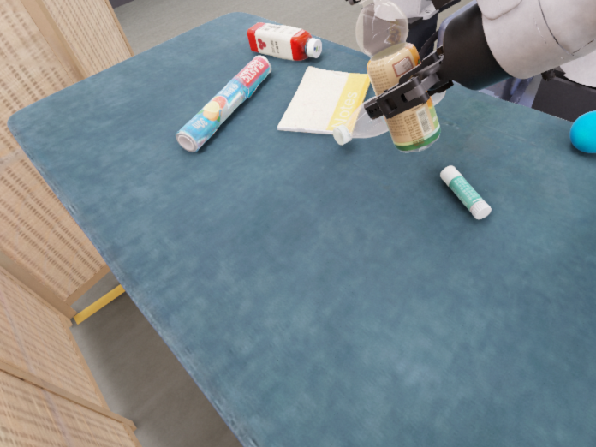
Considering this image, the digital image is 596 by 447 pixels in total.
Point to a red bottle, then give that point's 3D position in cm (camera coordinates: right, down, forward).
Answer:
(277, 47), at (-4.7, -41.6, 90.0)

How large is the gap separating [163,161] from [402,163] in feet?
1.438

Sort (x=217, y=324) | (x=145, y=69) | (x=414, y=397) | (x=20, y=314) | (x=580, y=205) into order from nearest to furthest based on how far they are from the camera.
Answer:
(x=414, y=397), (x=217, y=324), (x=580, y=205), (x=145, y=69), (x=20, y=314)

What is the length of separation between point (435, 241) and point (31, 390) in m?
0.829

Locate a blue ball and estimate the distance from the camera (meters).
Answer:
(592, 136), 0.552 meters

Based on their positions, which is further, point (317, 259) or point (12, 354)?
point (12, 354)

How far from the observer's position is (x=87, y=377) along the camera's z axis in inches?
46.61

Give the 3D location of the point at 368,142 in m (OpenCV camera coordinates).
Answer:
(0.127, -0.145, 0.678)

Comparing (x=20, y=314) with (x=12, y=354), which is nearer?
(x=12, y=354)

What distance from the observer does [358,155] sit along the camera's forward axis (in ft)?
2.165

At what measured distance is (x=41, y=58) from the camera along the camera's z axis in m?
1.038

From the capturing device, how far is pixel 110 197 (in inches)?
26.71

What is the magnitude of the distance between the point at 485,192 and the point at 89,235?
62.4 cm

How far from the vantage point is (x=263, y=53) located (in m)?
0.944

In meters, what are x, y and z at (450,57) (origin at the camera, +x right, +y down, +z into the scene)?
(0.144, -0.156, 0.352)

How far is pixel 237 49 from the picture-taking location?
98.9 cm

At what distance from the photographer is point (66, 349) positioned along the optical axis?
1185mm

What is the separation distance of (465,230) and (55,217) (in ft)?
4.047

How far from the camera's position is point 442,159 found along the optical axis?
624 mm
